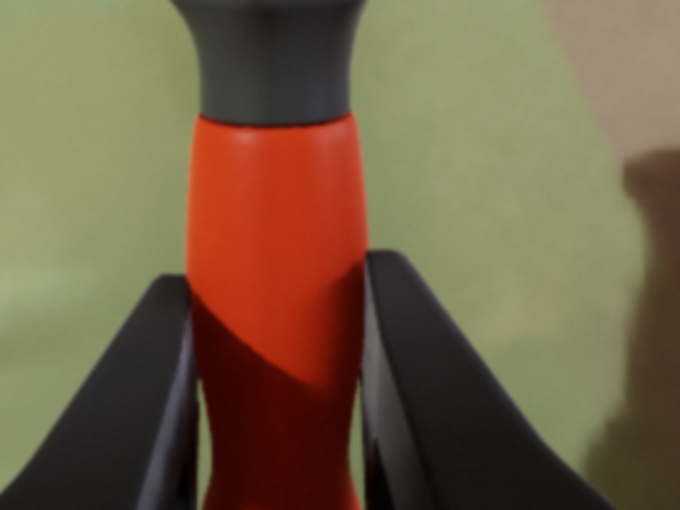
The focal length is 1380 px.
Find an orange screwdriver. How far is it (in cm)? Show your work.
Pixel: (289, 457)
Endpoints: (184, 232), (369, 232)
Size in the image = 369 - 184 = 185 px
Actual size ~ 1.5 cm
Depth = focal length * actual size / size in the image = 1380 * 1.5 / 185 = 11.2 cm
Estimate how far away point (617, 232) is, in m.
0.17
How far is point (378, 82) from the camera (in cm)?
16.6
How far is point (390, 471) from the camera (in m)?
0.09
